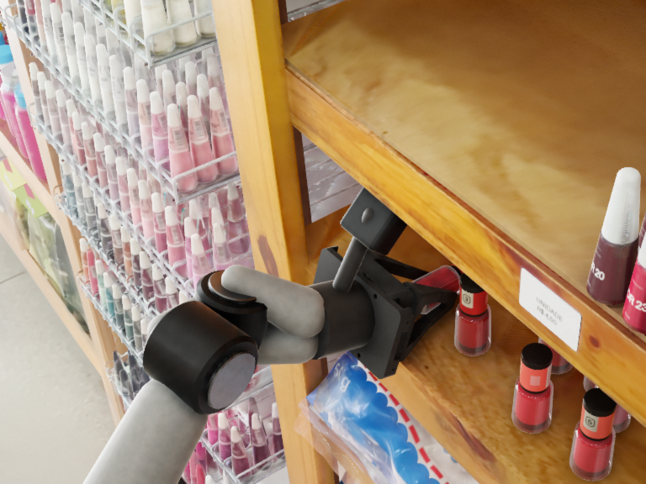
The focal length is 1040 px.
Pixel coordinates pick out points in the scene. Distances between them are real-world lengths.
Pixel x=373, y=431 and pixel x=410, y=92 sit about 343 millimetres from each other.
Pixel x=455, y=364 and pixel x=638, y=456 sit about 158 millimetres from each other.
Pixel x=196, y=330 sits 713 millimetres from the camera.
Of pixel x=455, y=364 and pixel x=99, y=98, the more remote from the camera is pixel x=99, y=98.
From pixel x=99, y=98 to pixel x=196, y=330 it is 446 millimetres.
